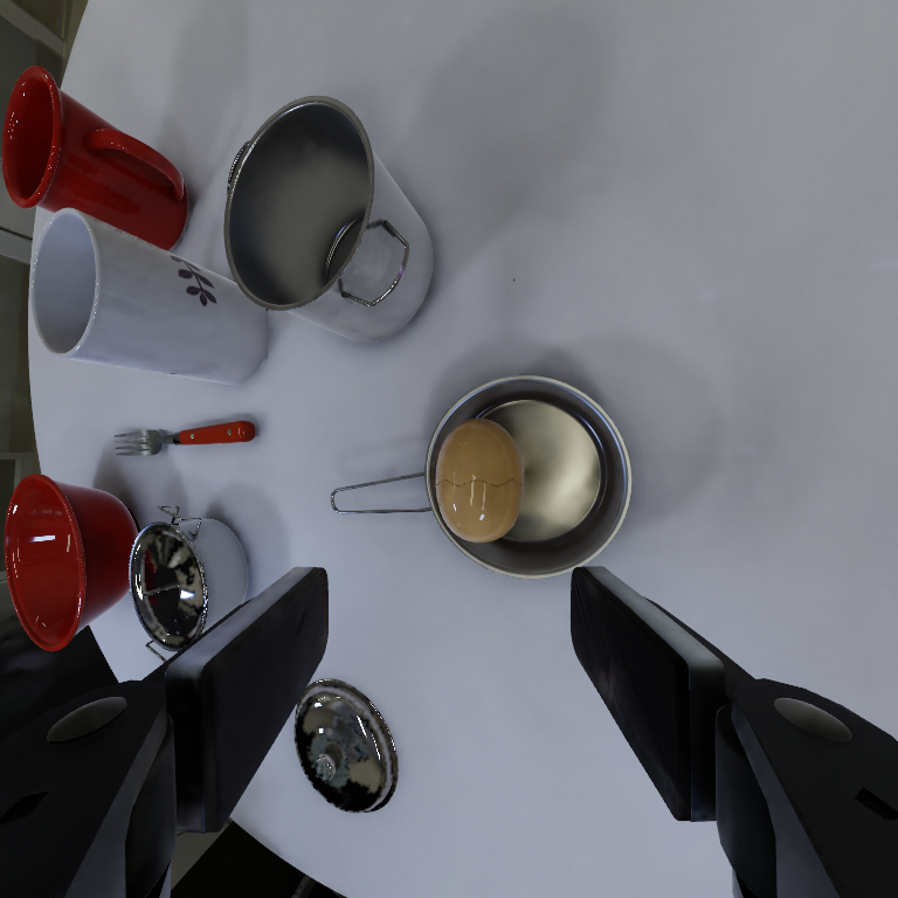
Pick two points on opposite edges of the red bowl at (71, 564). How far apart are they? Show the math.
Real size: about 15.1 cm
Edge pixels: (50, 651), (79, 486)
Size in the image = sqrt((79 - 50)^2 + (651 - 486)^2) = 168 px
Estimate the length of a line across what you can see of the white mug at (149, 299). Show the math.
Real size: about 7.8 cm
Edge pixels: (119, 367), (171, 253)
Size in the image = sqrt((171 - 119)^2 + (367 - 253)^2) = 125 px
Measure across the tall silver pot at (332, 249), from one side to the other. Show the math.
Real size: about 9.5 cm
Edge pixels: (237, 282), (396, 184)
Size in the image = sqrt((396 - 237)^2 + (282 - 184)^2) = 187 px
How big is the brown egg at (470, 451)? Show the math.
Real size: about 3.9 cm
Edge pixels: (439, 451), (518, 451)
Size in the image = 518 - 439 = 79 px
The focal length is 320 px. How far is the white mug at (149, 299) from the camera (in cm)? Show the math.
Distance = focal length * real size / size in the image = 320 * 7.8 / 125 = 20.0 cm
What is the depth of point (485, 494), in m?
0.141
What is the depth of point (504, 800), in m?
0.189
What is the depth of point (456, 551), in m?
0.196
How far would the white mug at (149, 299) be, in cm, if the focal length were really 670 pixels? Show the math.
Distance = focal length * real size / size in the image = 670 * 7.8 / 125 = 41.8 cm
